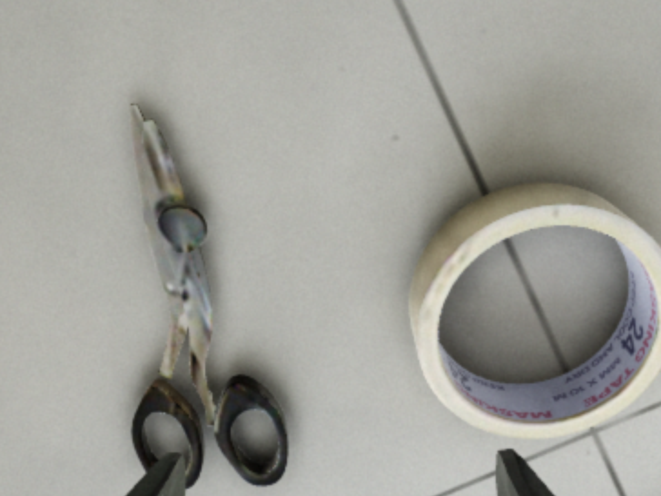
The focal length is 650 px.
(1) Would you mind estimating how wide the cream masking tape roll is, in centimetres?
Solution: 9.0cm
